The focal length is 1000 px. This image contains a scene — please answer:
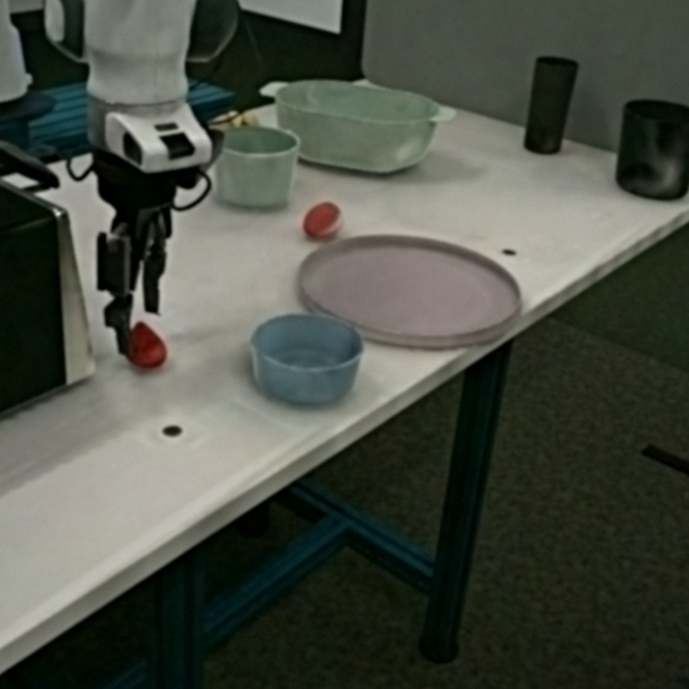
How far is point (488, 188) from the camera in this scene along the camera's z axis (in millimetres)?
1533

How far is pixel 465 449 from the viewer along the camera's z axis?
1.492 meters

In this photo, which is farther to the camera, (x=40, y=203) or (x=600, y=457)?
(x=600, y=457)

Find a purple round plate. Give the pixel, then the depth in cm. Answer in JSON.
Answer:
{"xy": [430, 284], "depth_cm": 122.5}

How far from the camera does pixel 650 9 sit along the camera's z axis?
62.87 inches

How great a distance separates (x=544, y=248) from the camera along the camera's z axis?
1351 millimetres

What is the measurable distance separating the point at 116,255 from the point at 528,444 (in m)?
1.513

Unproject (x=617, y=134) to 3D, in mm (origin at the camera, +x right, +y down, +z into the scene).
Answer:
(463, -356, 1705)

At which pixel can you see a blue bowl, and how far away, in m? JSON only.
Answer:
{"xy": [299, 361], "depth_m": 1.045}

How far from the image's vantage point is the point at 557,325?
2.738 m

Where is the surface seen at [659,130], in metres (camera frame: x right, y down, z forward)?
(0.460, -0.313, 1.473)

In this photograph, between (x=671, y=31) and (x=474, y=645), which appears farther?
(x=474, y=645)

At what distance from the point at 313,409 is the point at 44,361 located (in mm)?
259

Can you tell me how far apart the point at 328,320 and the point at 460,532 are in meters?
0.624

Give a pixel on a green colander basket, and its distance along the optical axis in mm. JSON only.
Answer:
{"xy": [352, 129], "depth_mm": 1480}

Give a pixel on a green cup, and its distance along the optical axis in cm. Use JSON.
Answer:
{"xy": [248, 155], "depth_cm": 133.7}

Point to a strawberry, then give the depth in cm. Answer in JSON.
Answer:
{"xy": [147, 339], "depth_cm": 99.5}

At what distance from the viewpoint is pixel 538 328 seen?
2.714 meters

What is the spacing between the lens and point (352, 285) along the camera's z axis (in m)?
1.207

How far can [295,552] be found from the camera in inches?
65.34

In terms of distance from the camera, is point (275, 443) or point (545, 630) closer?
point (275, 443)

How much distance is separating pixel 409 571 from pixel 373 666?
170 millimetres
